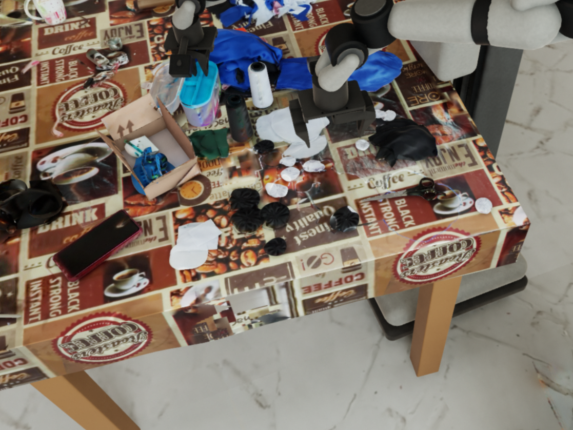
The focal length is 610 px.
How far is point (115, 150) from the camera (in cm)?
121.8
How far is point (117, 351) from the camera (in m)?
1.145
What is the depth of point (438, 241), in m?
1.116
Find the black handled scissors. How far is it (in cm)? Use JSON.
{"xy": [408, 192], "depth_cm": 117.8}
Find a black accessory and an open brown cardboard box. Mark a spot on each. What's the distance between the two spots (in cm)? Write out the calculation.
Black accessory: at (26, 204), depth: about 120.0 cm
Open brown cardboard box: at (129, 121), depth: about 127.6 cm
Gap across the image: about 25.0 cm
Depth gap = 127.6 - 120.0 = 7.6 cm
Straight-line distance = sqrt(gap across the image^2 + depth gap^2) = sqrt(25.0^2 + 7.6^2) = 26.1 cm
